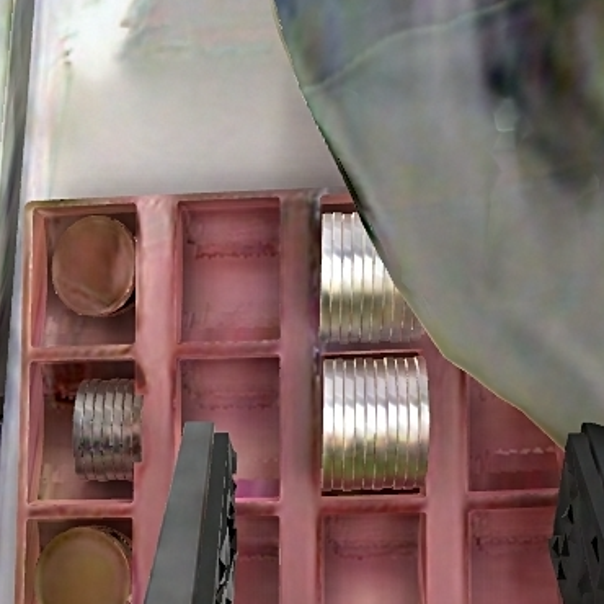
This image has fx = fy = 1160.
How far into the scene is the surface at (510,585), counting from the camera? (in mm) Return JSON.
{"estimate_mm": 226}
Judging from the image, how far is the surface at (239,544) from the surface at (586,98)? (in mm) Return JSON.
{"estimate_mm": 115}
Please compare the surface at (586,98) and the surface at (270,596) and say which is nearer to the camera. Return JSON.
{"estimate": "surface at (586,98)"}
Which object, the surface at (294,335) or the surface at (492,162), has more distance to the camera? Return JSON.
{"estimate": "surface at (294,335)"}
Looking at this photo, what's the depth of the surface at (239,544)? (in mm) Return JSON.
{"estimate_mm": 226}
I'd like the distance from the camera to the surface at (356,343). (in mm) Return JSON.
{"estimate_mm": 214}
